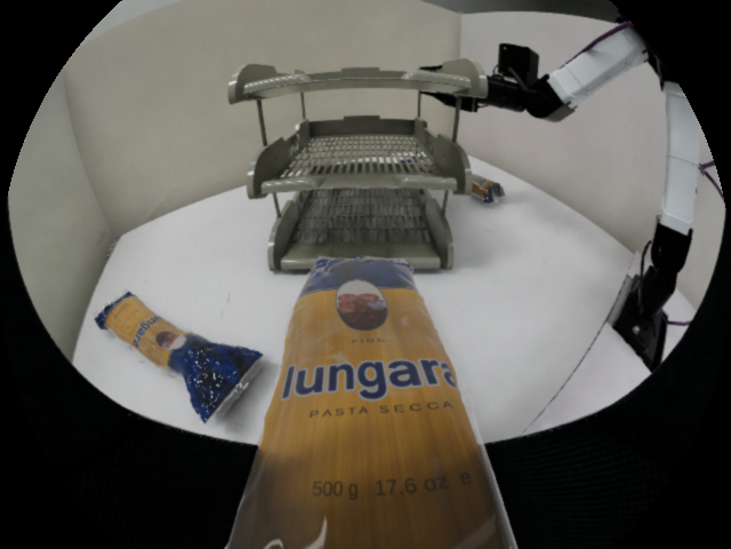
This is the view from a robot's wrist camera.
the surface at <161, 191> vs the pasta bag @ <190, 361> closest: the pasta bag @ <190, 361>
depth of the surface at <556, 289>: 29.2 centimetres
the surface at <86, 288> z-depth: 30.4 centimetres
